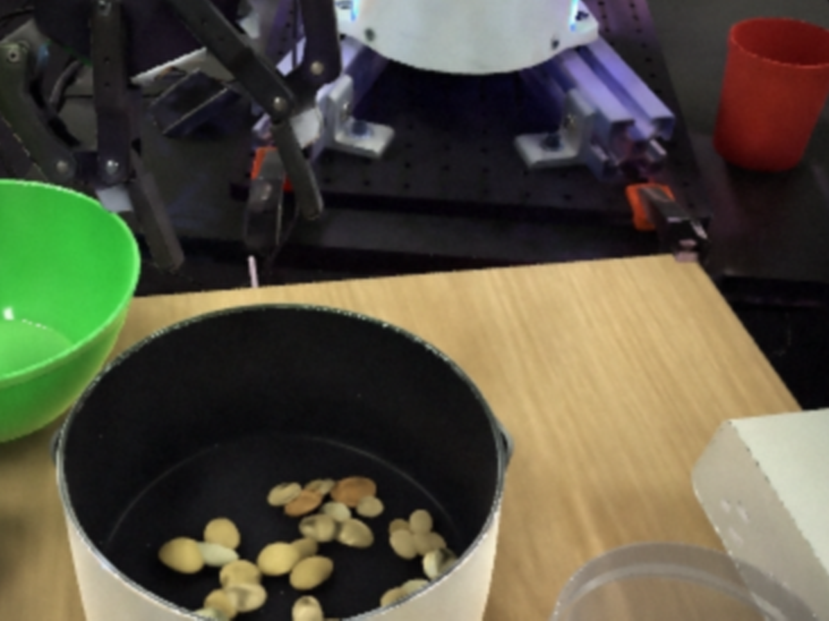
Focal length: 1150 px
Question: how wide would u say the red cup at pixel 780,55 is
Measure in cm. A rough figure will do.
Answer: 7 cm

Question: Please report the distance between the lens and the red cup at pixel 780,55. Measure in cm. A rough figure will do.
Answer: 79 cm

Question: How long would the red cup at pixel 780,55 be if I held it up to a ruler? Measure in cm. A rough figure will do.
Answer: 10 cm

